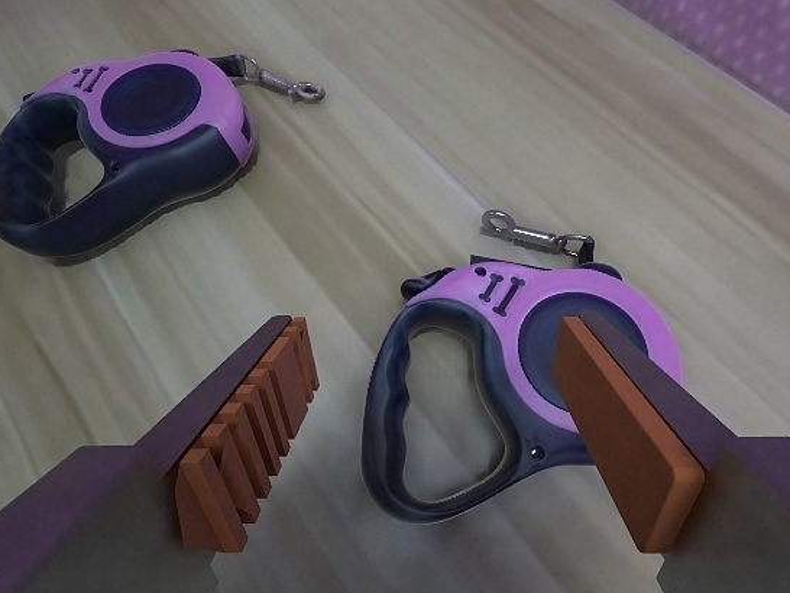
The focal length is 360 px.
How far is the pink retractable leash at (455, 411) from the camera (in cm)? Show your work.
Actual span ≈ 12.9 cm
Edges: (366, 490), (616, 269)
Span in the image = √((616 - 366)² + (490 - 269)²) = 334 px
Distance from the camera = focal length × actual span / span in the image = 360 × 12.9 / 334 = 13.9 cm
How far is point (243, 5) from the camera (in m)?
0.246
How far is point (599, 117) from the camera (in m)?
0.211
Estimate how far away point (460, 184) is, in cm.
19.7
